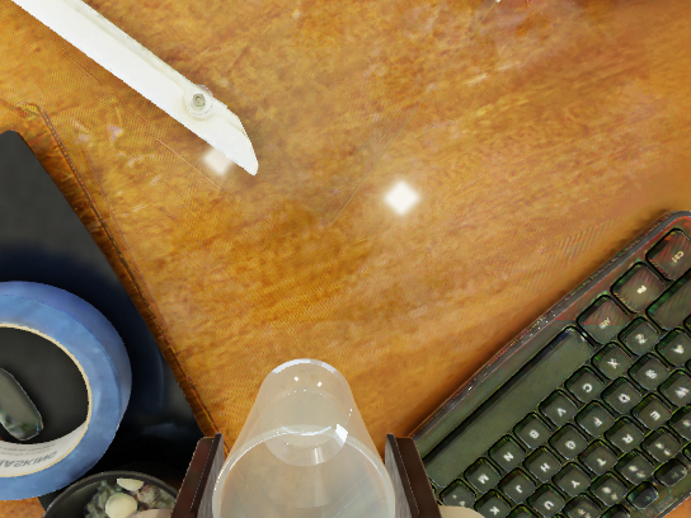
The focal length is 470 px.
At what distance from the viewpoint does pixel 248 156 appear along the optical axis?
20.6cm

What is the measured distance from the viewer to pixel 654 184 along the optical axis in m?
0.27

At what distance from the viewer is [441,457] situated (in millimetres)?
272

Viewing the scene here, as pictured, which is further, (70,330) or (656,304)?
(656,304)

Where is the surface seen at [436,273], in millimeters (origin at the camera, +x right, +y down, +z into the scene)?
(49, 8, 265)

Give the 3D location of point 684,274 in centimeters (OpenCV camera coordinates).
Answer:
(17.5, 0.8, 26.3)

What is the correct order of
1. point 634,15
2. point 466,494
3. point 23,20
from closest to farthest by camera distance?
1. point 23,20
2. point 634,15
3. point 466,494

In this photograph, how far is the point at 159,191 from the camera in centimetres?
24.0

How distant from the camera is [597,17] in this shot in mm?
243

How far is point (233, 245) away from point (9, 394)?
13.9 cm

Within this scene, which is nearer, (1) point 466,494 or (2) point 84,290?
(2) point 84,290

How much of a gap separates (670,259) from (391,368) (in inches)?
6.05

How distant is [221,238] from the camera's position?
249mm

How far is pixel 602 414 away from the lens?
0.892 ft

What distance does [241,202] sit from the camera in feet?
0.81

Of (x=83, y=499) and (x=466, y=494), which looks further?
(x=466, y=494)

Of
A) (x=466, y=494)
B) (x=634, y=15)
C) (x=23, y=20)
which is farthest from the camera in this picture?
(x=466, y=494)

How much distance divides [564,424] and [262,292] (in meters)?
0.18

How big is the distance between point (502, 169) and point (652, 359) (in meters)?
0.13

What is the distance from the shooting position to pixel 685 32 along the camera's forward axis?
249 mm

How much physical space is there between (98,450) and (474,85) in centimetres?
26.5

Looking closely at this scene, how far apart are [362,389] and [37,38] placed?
0.25 m

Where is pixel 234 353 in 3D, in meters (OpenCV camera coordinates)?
(-0.063, 0.053, 0.264)
